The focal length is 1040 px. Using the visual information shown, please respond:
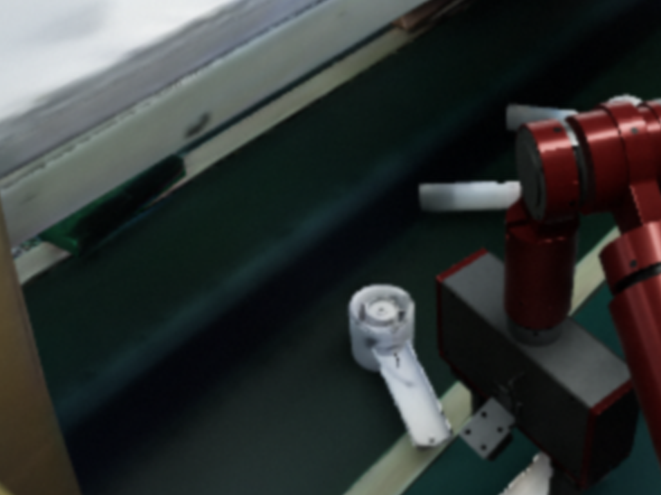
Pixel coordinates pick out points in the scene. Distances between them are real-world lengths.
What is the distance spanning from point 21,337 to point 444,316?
31.4 centimetres

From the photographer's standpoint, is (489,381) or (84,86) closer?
(84,86)

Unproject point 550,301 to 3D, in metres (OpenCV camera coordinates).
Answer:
(0.131, 0.032, 0.610)

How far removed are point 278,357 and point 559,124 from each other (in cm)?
46.7

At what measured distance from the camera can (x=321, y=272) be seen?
1.035m

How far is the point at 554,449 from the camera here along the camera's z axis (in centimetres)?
66.8

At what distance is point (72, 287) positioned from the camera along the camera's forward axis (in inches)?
40.88

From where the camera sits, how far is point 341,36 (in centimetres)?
57.4

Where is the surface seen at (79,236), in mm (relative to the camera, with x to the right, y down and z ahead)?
(-246, -11, 1055)

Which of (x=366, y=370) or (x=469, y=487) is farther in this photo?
(x=366, y=370)

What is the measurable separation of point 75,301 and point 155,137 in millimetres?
555

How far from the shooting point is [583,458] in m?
0.641

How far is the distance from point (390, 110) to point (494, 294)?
0.594 metres

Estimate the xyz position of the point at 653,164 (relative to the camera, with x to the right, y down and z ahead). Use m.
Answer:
(0.172, -0.044, 0.539)

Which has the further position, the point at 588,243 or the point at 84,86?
the point at 588,243

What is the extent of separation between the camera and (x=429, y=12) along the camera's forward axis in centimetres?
139.4

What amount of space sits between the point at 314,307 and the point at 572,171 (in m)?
0.490

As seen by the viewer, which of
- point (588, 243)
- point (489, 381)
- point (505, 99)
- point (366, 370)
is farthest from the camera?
point (505, 99)

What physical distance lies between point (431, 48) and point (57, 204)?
0.934 metres

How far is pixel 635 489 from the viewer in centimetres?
81.8

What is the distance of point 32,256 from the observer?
1071mm

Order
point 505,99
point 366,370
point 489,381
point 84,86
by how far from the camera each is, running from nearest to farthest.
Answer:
point 84,86, point 489,381, point 366,370, point 505,99

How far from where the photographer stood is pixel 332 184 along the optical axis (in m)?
1.138
